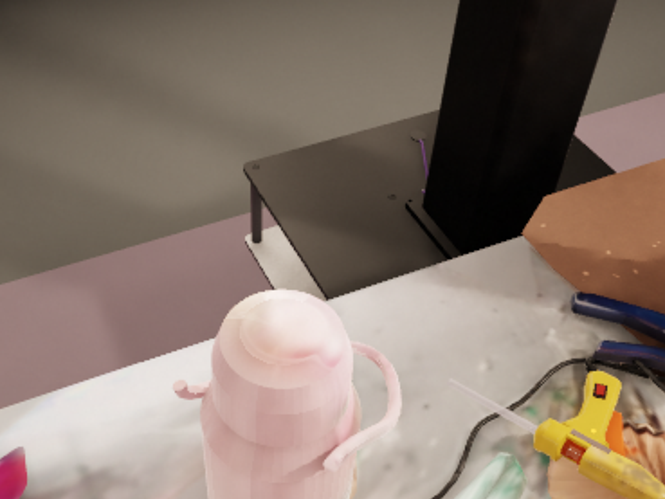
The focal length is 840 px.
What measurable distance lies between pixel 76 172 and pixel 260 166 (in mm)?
647

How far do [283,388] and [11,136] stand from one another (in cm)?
163.1

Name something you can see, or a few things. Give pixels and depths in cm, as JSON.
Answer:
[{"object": "yellow hot glue gun", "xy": [593, 454], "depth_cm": 67.0}, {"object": "pink water bottle", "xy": [325, 478], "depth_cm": 56.1}]

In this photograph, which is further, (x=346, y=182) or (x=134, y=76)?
(x=134, y=76)

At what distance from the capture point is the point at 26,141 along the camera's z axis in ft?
6.268

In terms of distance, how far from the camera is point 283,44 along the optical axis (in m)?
2.258

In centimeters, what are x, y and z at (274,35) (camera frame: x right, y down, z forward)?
(-15.8, -58.7, 228.8)

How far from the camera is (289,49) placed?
2241mm

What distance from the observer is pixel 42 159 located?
73.56 inches

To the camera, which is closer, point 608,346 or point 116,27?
point 608,346

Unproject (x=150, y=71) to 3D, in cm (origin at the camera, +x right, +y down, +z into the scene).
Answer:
(-46.9, -46.0, 213.7)

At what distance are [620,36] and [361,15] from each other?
723 millimetres

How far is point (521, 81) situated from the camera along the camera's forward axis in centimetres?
102.3

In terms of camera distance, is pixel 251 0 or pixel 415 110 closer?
pixel 415 110

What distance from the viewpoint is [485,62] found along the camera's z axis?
1053 mm

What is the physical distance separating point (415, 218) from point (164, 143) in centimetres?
83.5

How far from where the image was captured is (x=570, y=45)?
102.0cm

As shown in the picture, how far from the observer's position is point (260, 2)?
7.900 ft
